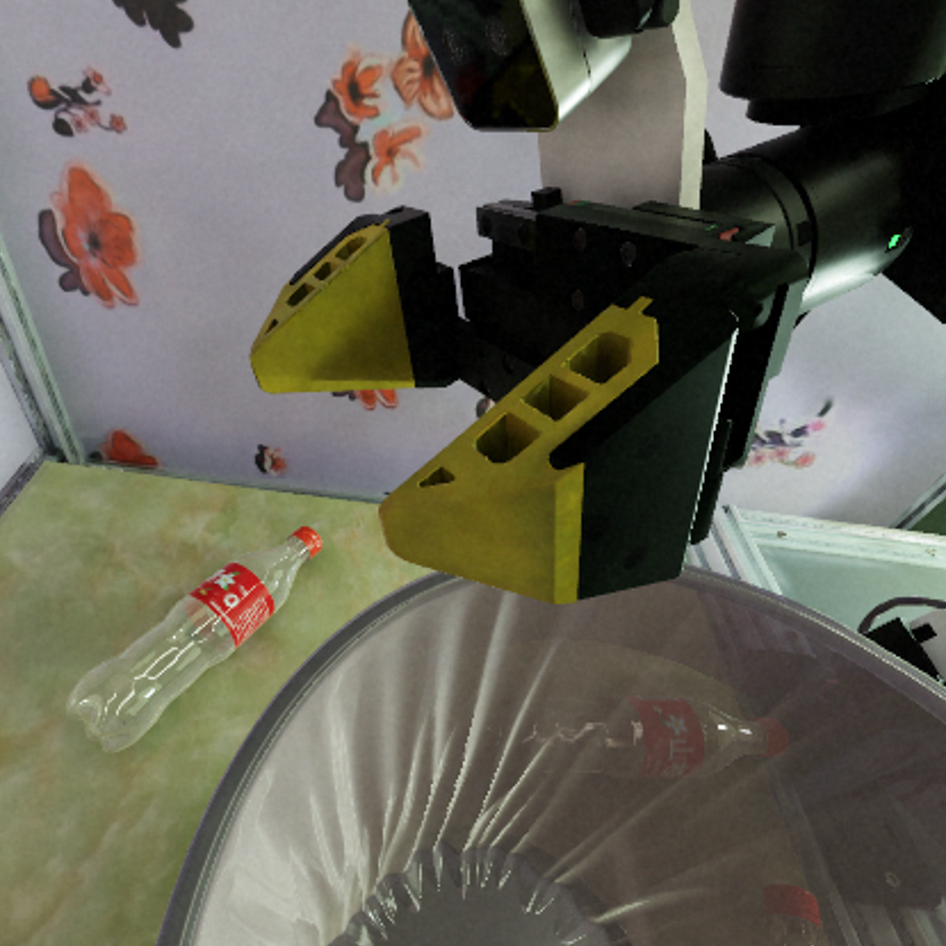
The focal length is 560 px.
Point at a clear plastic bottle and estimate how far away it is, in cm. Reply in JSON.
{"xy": [133, 684], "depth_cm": 38.9}
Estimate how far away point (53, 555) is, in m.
0.525
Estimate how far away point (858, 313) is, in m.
0.518
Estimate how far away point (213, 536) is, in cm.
56.1
